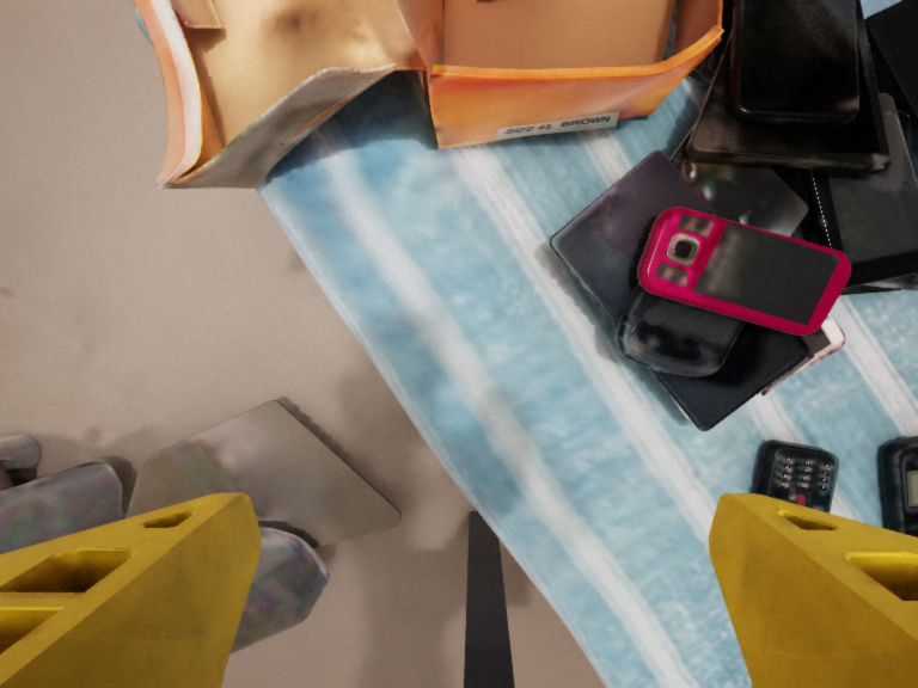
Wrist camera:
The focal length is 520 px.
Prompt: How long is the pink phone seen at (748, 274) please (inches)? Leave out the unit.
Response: 4.4

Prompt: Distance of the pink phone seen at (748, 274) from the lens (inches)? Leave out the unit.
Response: 11.3

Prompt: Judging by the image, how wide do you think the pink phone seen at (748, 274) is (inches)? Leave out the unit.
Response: 2.0

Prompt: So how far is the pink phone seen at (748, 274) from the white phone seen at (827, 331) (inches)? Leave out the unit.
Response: 3.2

